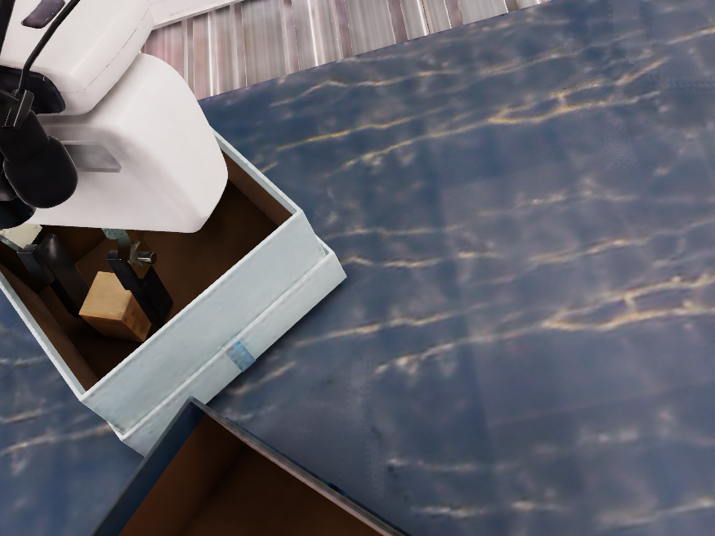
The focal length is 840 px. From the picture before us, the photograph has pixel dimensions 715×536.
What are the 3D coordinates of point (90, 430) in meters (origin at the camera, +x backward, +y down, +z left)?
(-0.492, 0.095, 0.156)

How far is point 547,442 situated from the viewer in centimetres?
41.9

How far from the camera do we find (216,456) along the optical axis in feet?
1.399

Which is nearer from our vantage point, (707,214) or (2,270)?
(707,214)

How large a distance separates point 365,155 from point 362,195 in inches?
1.22

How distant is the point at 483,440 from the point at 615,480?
67 millimetres

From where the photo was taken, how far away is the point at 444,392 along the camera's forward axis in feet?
1.464

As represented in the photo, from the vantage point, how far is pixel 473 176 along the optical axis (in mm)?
510

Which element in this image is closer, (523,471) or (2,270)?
(523,471)

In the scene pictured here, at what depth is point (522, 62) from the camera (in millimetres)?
544

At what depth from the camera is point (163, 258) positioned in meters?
0.532

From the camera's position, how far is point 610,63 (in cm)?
52.5

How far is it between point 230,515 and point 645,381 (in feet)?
0.729

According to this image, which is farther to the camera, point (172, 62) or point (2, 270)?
point (172, 62)

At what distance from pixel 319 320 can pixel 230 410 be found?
7.2 centimetres

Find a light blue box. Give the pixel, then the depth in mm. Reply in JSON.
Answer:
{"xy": [324, 283], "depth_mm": 481}

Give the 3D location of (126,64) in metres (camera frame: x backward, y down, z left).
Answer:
(-0.348, -0.084, 0.095)

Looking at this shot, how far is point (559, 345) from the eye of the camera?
442 mm
